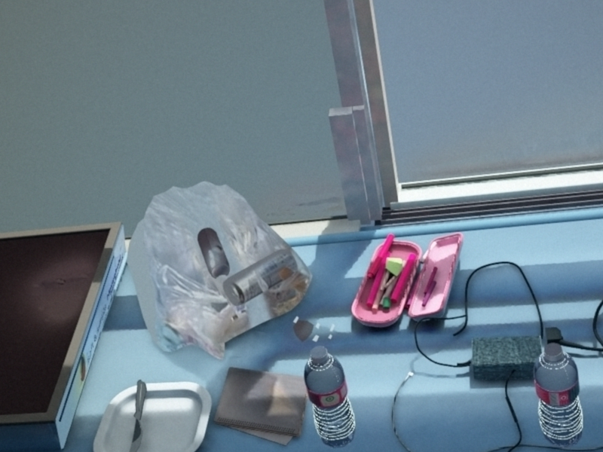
> Of the silver can located at 269,269 and the clear water bottle located at 338,433, which lies nearer to the camera?
clear water bottle
> From this vantage point, how far off is the flat brown rectangle located at 282,398 (cm)?
162
> What's the range from the camera to the dark rounded cylinder located at 213,248 (cm)?
181
> which one closer to camera, point 600,417 or point 2,365?
point 600,417
> Distance from camera: which is greater, point 433,202 or point 439,432?
point 433,202
